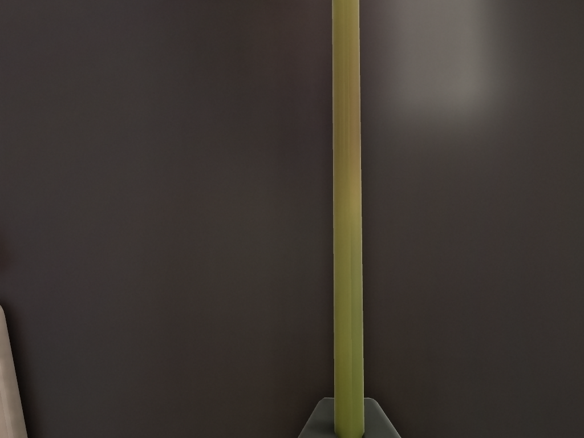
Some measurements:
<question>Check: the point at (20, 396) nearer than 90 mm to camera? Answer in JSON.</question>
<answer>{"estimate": false}</answer>
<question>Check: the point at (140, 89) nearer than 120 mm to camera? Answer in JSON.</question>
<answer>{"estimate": false}</answer>
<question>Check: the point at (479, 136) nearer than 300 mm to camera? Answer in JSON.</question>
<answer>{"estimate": true}</answer>
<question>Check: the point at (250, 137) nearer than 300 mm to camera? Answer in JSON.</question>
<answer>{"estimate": true}</answer>
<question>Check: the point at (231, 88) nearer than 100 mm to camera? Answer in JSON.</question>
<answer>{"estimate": false}</answer>
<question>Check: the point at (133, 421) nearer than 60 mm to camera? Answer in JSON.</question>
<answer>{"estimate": false}</answer>
